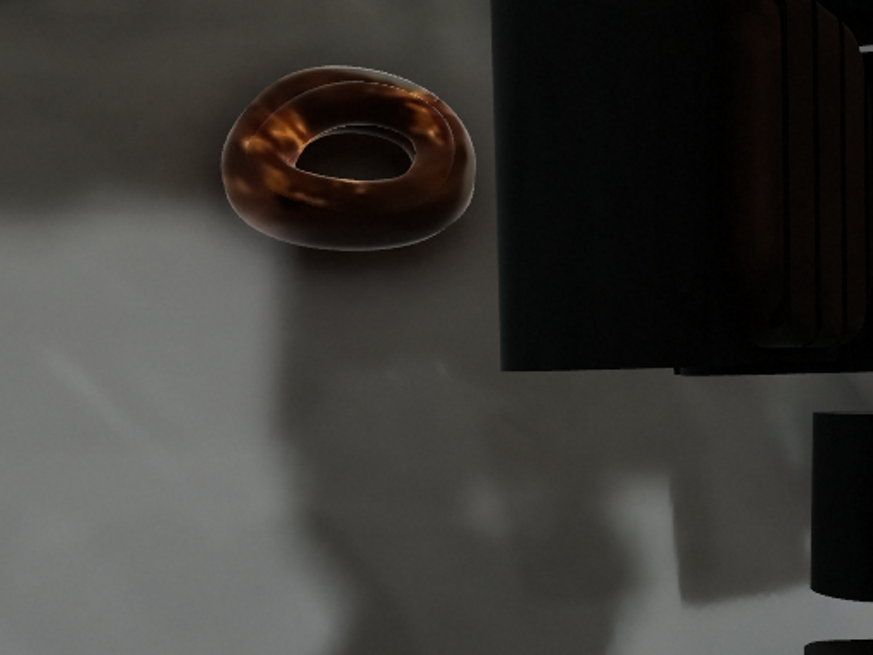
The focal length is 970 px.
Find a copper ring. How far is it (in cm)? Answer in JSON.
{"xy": [265, 143], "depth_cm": 14.7}
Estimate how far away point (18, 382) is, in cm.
12.7
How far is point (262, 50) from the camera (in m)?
0.174
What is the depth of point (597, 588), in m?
0.149
